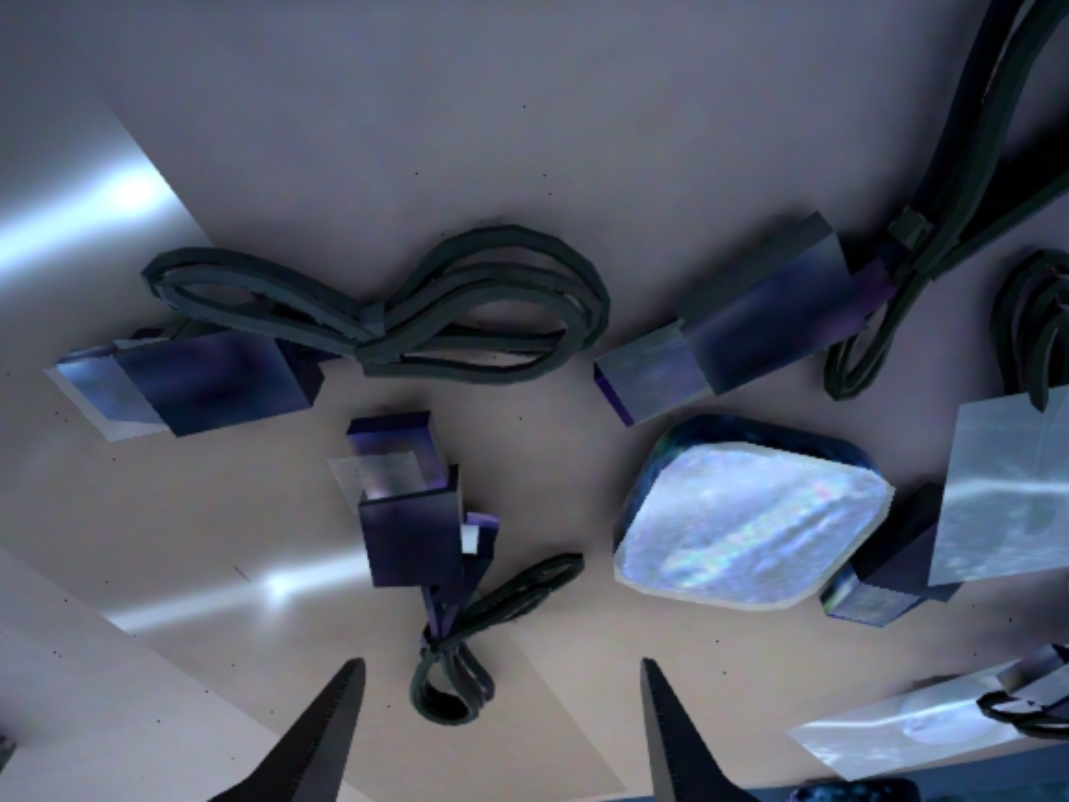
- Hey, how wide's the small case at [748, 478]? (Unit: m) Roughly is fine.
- About 0.04 m.
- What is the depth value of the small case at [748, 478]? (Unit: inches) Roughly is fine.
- About 4 in.
